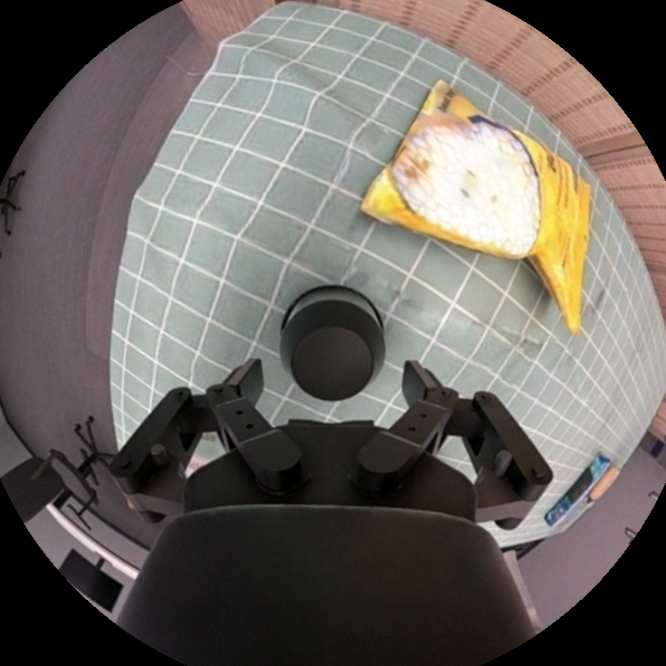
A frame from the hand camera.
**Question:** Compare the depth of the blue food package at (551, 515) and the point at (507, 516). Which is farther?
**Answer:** The blue food package at (551, 515).

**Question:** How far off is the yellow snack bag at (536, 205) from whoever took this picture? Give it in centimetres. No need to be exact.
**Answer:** 13 centimetres.

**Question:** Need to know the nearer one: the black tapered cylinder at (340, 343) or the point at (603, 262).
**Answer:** The black tapered cylinder at (340, 343).

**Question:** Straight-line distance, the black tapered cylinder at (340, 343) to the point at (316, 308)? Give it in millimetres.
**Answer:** 27 millimetres.

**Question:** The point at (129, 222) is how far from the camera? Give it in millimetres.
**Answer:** 183 millimetres.

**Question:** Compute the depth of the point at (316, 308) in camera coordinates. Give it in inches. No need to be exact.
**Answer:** 6 inches.

